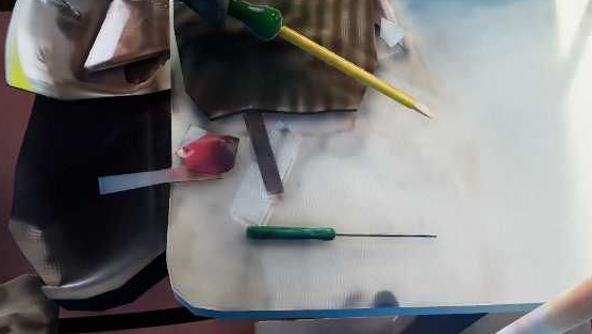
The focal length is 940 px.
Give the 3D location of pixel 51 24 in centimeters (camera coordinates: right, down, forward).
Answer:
(-20.4, -11.9, 78.6)

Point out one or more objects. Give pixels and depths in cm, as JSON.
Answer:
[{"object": "large green screwdriver", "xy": [258, 18], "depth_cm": 60.9}, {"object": "small green screwdriver", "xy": [266, 233], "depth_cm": 59.4}, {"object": "red scrap", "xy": [201, 155], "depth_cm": 60.7}, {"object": "translucent whitish strip", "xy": [252, 195], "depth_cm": 60.9}, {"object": "dark brown strip", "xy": [253, 130], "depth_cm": 62.3}]

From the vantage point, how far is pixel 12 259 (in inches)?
52.58

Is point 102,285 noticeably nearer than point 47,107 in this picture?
Yes

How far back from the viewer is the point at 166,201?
71.2 cm

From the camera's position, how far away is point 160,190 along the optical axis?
0.725 m

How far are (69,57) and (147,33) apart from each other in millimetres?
68

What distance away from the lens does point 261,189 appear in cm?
61.1

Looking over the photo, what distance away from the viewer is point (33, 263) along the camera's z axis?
2.434 feet

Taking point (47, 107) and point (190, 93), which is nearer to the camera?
point (190, 93)

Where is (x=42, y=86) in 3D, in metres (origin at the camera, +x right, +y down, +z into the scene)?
(-0.201, -0.063, 0.745)

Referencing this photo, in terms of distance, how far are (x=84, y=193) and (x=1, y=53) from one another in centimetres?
74.2

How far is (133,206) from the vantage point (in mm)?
740

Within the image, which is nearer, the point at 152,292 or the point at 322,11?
the point at 322,11

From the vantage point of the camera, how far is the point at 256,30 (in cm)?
61.3

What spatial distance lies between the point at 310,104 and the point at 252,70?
0.144 feet

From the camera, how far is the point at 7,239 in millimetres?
1344

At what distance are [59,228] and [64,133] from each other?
0.270ft
